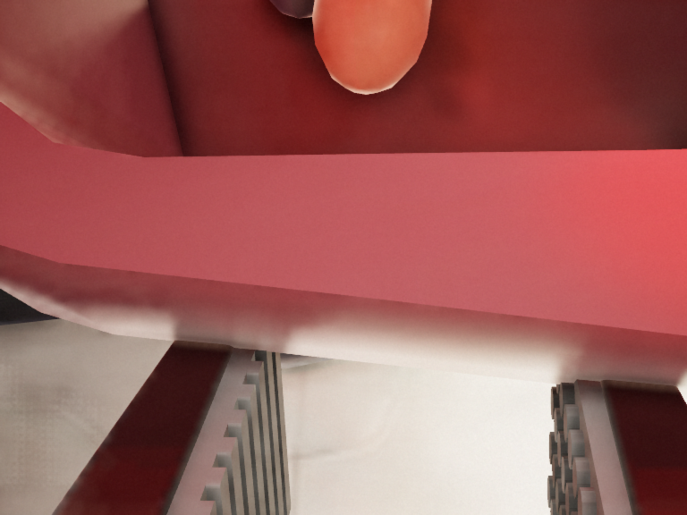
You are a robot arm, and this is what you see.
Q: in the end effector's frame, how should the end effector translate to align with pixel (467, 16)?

right by 0.5cm; up by 3.1cm

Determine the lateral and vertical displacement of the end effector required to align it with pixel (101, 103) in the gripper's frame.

left by 3.2cm; up by 2.8cm

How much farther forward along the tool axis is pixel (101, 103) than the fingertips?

1.7cm

